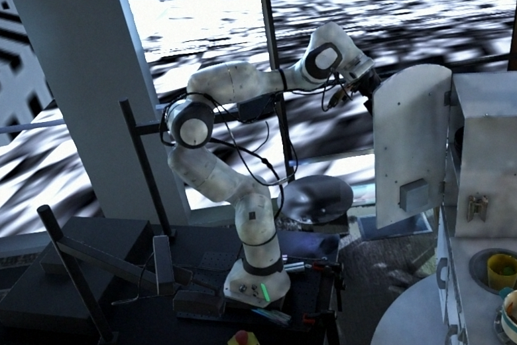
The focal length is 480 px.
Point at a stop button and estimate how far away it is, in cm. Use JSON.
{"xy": [242, 341], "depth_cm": 141.4}
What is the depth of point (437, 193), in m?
1.571
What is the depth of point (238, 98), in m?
1.277
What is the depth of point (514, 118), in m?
1.128
